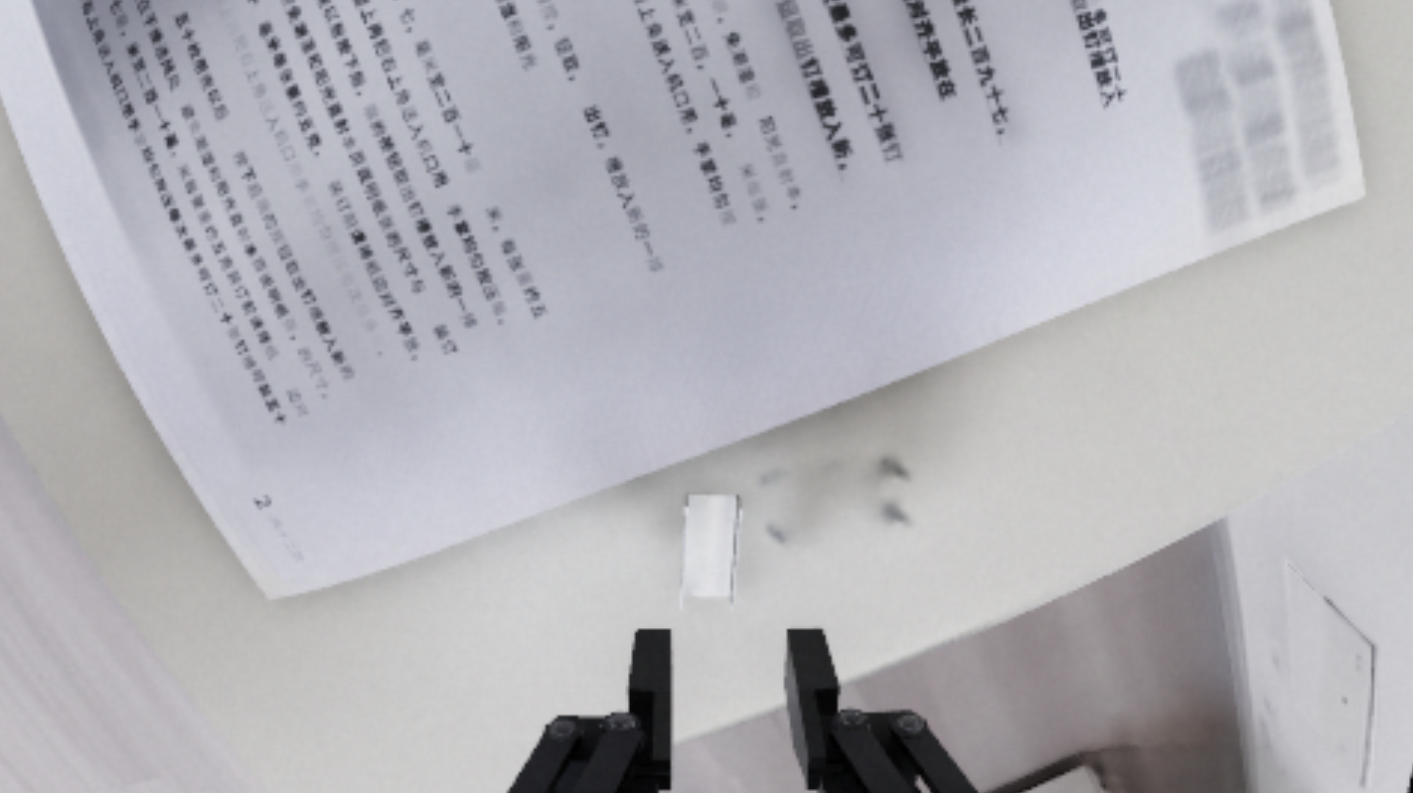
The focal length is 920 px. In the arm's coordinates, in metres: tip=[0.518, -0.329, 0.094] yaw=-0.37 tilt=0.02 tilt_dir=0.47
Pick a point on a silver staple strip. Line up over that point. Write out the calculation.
Silver staple strip: pixel (719, 520)
Going straight down, the gripper lands at: (720, 570)
Error right in the image ≈ -0.001 m
Error up in the image ≈ 0.014 m
Image right, in the arm's axes = (cos(yaw), sin(yaw)) = (cos(-0.37), sin(-0.37)) = (0.932, -0.362)
Image up, in the arm's axes = (-sin(yaw), cos(yaw)) = (0.362, 0.932)
Move = error right · image right + error up · image up = -0.001 · (0.932, -0.362) + 0.014 · (0.362, 0.932) = (0.004, 0.013) m
Target = tip + move = (0.518, -0.329) + (0.004, 0.013) = (0.522, -0.316) m
Length of the move = √(0.004² + 0.013²) = 0.014 m
Lined up before moving (within 0.02 m)? 0.014 < 0.02, so yes
